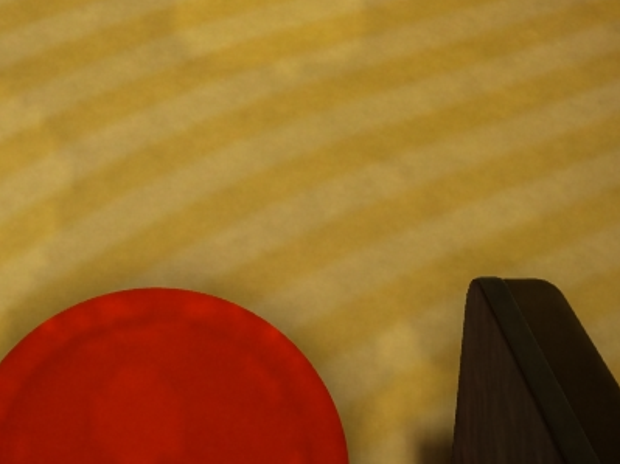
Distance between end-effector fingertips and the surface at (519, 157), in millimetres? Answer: About 50 millimeters.
